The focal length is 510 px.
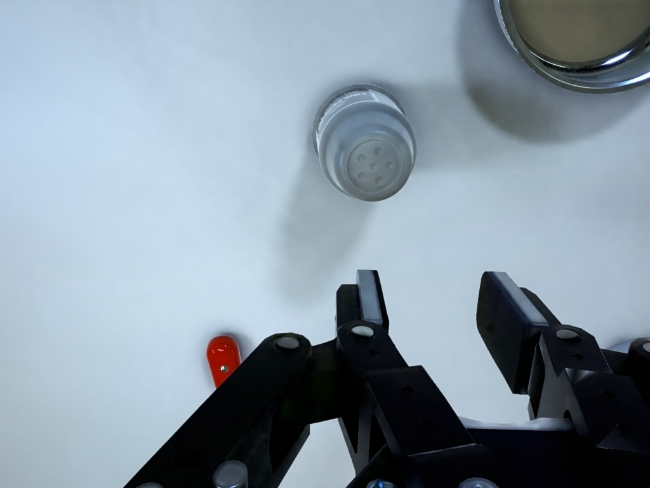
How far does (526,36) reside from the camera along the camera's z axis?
233 millimetres

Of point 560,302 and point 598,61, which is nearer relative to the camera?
point 598,61

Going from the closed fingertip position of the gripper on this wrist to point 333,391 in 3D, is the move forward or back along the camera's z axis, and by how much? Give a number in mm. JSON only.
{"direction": "back", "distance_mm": 51}

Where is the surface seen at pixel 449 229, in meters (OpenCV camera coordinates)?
(0.066, -0.008, 0.269)

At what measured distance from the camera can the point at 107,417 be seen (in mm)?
313

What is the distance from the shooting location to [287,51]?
0.235 m

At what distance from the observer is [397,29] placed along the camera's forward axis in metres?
0.232

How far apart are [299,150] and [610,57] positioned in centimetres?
15.2

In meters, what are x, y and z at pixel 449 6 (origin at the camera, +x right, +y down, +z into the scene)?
(0.056, -0.107, 0.229)

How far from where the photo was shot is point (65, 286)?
27.9 cm

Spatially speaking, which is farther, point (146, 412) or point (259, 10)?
point (146, 412)

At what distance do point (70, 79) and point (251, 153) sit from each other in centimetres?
9.0

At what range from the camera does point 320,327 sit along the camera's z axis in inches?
11.45

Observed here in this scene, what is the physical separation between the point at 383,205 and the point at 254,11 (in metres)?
0.110

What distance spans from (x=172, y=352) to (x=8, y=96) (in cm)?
15.6

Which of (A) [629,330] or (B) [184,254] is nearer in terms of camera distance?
(B) [184,254]

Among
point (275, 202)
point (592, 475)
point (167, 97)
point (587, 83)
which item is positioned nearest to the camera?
point (592, 475)

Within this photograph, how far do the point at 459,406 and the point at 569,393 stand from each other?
23.0cm

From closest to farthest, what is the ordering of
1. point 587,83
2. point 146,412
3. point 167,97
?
point 587,83, point 167,97, point 146,412

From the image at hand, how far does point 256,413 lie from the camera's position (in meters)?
0.095

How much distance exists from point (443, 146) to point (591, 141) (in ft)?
0.241

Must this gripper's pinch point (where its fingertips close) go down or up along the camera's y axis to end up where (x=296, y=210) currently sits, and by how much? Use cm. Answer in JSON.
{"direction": "up", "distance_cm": 3.5}

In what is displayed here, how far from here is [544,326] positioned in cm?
13.1

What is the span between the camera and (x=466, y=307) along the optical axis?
287 mm

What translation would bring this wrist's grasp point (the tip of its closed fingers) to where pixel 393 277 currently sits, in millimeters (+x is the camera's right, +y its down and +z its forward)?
(4, 1, 109)

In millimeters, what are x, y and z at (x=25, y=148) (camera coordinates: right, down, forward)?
(-148, -47, 250)

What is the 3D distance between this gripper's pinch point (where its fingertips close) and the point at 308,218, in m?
0.109
